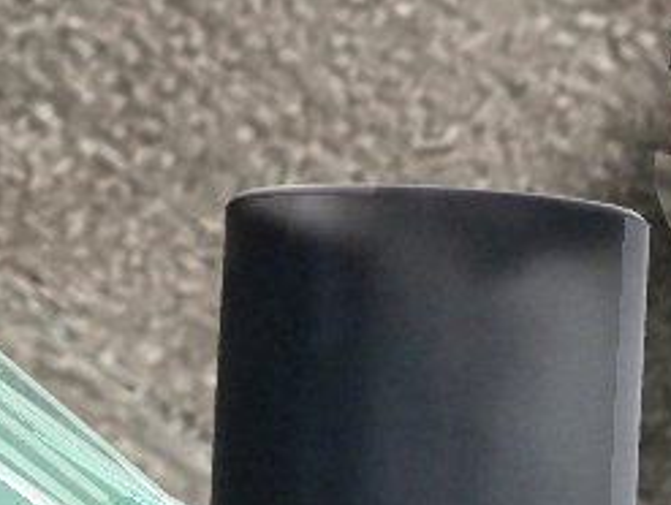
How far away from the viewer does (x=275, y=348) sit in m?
0.086

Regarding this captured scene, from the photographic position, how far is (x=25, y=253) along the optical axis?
22.1 cm

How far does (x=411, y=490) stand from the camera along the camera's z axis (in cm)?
8.1

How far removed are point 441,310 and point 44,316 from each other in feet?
0.504

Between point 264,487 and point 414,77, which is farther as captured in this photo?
point 414,77

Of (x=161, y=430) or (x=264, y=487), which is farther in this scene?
(x=161, y=430)

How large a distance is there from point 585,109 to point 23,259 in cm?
11.8

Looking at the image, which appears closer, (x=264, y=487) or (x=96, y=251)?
(x=264, y=487)

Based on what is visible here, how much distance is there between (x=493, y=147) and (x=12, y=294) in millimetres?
101

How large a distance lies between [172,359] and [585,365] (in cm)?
14.7

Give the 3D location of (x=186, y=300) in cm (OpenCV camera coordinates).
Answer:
(-3.0, 1.0, 22.2)

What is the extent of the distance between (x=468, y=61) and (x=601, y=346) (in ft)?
0.490

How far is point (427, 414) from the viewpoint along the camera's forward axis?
8.1cm

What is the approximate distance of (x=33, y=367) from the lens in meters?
0.220

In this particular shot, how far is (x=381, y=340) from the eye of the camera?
82mm

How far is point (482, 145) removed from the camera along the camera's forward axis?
0.227 metres

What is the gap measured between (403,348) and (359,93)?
149mm

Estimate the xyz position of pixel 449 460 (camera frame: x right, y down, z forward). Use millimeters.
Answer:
(9, 16, 81)

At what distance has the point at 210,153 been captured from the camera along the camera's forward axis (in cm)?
22.3

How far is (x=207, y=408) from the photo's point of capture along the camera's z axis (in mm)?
222

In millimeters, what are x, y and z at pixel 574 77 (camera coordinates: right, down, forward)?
(50, -37, 228)
